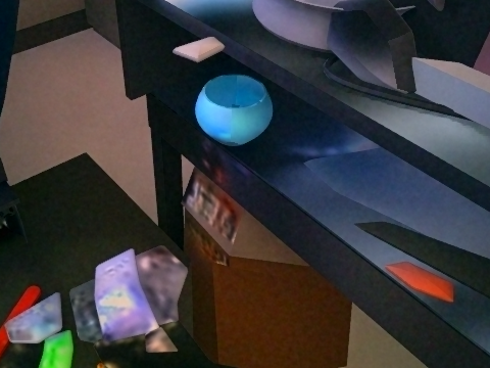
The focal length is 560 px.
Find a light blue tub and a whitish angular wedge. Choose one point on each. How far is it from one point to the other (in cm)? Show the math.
Light blue tub: pixel (244, 119), depth: about 75.1 cm
Whitish angular wedge: pixel (51, 323), depth: about 85.7 cm
Offset in the image plane: about 41.3 cm
Depth offset = 85.7 - 75.1 = 10.6 cm
Total distance = sqrt(offset in the image plane^2 + depth offset^2) = sqrt(41.3^2 + 10.6^2) = 42.6 cm
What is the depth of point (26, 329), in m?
0.848
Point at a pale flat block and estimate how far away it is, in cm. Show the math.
Pixel: (195, 54)
Edges: (181, 56), (222, 43)
Size in the image = sqrt((222 - 181)^2 + (56 - 43)^2) = 43 px
Actual size: about 4.6 cm
Distance = focal length * actual size / size in the image = 560 * 4.6 / 43 = 59.9 cm
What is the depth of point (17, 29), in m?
2.529
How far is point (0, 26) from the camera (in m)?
0.726
